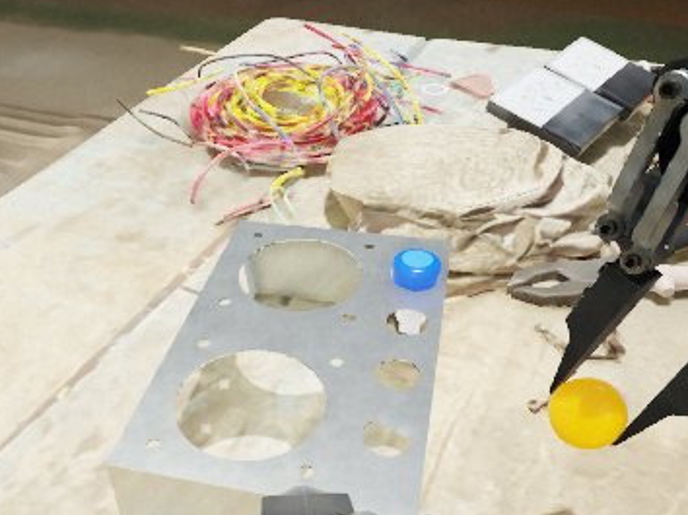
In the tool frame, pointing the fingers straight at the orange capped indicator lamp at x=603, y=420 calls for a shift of 111 mm to the right and 19 mm up.
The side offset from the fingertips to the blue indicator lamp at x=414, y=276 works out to 68 mm to the right.
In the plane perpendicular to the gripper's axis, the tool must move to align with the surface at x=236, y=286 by 30 mm to the left and 67 mm up.
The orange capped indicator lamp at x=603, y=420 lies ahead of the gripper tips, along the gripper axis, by 20 mm.
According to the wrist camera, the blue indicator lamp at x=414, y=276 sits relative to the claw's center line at 72 mm up.
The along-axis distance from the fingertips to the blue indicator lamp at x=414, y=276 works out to 151 mm.
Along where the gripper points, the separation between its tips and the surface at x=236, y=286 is 167 mm.
